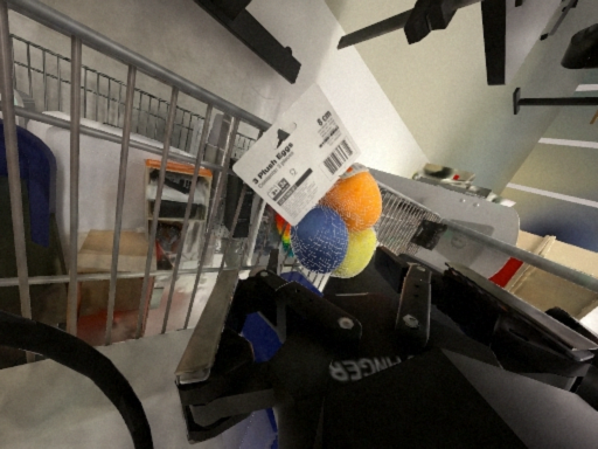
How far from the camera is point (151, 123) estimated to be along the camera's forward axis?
25.25 inches

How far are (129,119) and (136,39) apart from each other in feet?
2.48

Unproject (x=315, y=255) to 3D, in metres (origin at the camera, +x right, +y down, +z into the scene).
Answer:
(0.017, 0.031, 0.182)

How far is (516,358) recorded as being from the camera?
6.8 cm

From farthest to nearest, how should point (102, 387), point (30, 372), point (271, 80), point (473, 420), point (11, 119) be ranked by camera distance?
point (271, 80)
point (30, 372)
point (11, 119)
point (102, 387)
point (473, 420)

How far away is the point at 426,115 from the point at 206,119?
197.3cm

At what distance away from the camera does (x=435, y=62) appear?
1289 millimetres

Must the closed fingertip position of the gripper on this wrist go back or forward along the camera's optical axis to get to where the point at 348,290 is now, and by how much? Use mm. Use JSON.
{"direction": "forward", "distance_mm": 114}

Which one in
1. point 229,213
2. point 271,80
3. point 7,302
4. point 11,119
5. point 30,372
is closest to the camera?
point 11,119

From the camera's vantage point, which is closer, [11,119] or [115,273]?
[11,119]

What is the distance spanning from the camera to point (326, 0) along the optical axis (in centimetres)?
76.3

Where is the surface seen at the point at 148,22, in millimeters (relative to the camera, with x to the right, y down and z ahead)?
(-443, -595, 542)

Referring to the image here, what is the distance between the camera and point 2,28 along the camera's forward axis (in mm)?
76

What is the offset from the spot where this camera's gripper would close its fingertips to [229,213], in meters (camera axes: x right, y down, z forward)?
(-0.299, -0.069, 0.552)

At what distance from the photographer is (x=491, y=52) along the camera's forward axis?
244mm

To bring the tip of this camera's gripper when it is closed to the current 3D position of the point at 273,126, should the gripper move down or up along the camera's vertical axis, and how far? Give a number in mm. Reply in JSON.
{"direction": "up", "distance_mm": 104}

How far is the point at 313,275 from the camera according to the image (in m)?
1.68

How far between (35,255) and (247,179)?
52.0 cm

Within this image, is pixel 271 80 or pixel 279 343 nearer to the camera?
pixel 279 343

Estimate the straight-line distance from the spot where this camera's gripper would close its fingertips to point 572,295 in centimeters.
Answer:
71.8

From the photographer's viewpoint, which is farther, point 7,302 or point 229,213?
point 229,213

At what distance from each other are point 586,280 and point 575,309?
199mm

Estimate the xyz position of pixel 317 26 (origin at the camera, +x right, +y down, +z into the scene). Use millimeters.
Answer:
(78, -849, 786)

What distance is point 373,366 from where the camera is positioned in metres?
0.06

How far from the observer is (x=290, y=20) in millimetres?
726

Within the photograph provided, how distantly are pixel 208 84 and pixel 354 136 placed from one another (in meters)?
0.86

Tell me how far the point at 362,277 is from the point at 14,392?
0.33 meters
